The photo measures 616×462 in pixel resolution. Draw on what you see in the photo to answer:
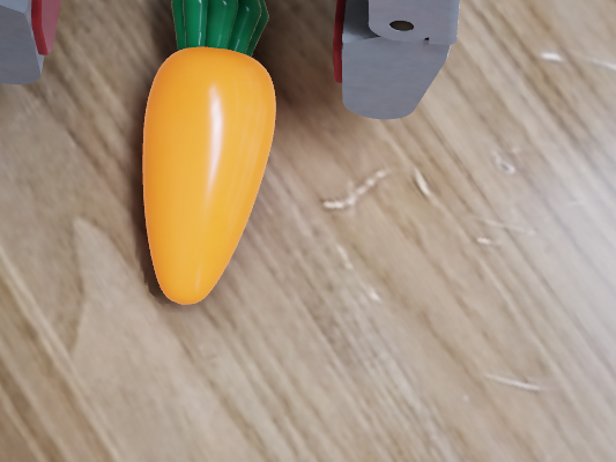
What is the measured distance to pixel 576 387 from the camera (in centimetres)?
53.3

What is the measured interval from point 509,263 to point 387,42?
0.10 meters

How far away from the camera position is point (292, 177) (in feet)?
1.82

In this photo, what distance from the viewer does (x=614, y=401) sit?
0.53 meters

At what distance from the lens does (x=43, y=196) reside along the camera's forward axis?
560mm

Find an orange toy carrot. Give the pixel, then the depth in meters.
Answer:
(199,216), 0.525 meters

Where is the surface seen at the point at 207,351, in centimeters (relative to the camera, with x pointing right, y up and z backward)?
(-2.9, -3.5, -54.5)

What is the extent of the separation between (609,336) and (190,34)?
0.15m

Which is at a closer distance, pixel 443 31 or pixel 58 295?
pixel 443 31

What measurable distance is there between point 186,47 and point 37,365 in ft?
0.33

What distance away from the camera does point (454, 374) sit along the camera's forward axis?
0.54 m

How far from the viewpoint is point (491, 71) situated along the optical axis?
0.56 meters

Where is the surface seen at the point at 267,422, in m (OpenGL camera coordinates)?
(-0.011, -0.054, -0.538)

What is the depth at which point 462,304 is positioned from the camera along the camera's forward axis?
21.32 inches

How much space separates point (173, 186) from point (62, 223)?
49 mm

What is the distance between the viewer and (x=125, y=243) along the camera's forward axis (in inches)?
21.82

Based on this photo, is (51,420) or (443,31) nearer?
(443,31)
